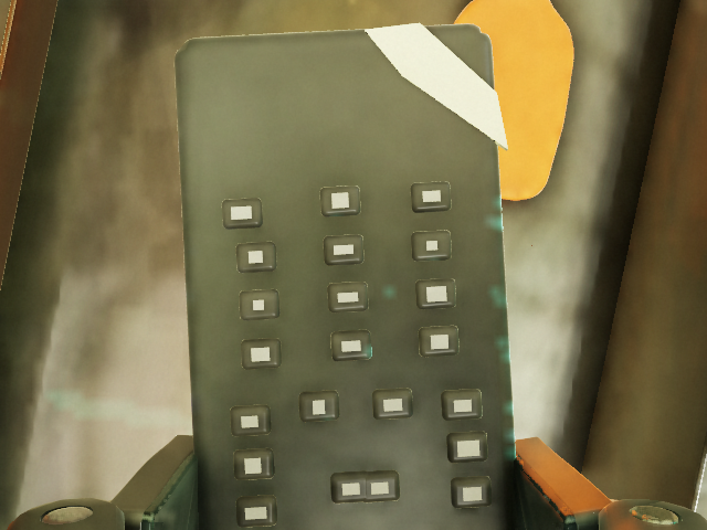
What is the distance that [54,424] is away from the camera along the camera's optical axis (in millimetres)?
280

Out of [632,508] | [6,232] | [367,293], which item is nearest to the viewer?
[632,508]

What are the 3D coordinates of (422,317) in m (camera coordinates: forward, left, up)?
(0.100, -0.011, -0.008)

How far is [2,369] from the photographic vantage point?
27.9 cm

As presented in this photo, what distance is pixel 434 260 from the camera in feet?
0.328

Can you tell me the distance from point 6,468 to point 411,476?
248mm

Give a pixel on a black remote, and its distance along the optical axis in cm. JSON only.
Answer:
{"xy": [370, 321], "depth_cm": 10.0}

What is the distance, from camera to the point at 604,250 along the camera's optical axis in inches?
11.03

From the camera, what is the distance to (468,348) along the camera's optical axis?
0.100m

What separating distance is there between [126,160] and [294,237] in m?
0.204

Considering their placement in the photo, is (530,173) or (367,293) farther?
(530,173)

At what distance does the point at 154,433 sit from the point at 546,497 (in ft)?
0.754

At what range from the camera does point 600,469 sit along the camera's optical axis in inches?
10.36

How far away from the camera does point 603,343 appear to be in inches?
11.04

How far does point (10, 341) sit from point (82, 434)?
51 mm

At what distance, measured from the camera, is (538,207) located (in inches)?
11.02

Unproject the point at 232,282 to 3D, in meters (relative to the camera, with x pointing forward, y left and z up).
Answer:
(0.100, 0.019, -0.003)

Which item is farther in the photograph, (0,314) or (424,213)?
(0,314)
